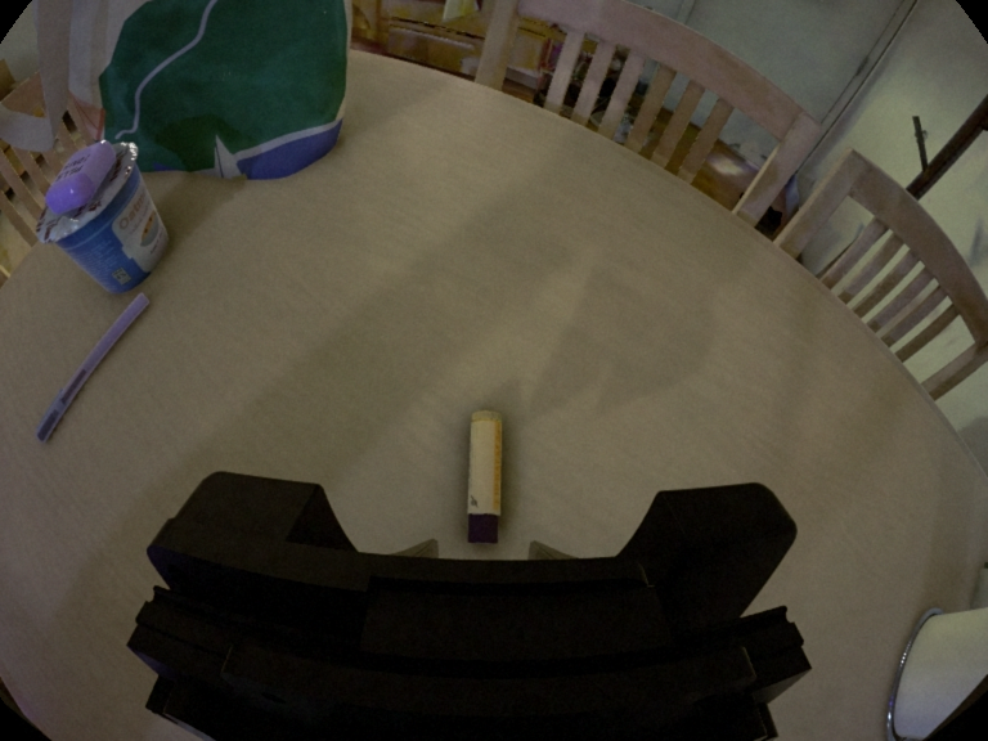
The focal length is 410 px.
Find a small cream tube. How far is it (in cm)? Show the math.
Position in the image: (490, 461)
Opposite edges: (483, 512), (486, 410)
Size in the image = √((486 − 483)² + (512 − 410)²) = 102 px
True size ≈ 5.2 cm
Depth = focal length × true size ÷ size in the image = 410 × 5.2 ÷ 102 = 20.9 cm
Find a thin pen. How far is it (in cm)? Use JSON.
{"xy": [134, 313], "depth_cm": 20.9}
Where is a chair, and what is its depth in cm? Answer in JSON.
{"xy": [638, 27], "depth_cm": 38.5}
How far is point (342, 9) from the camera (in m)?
0.195
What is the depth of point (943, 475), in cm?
26.1
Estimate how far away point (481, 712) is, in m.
0.024
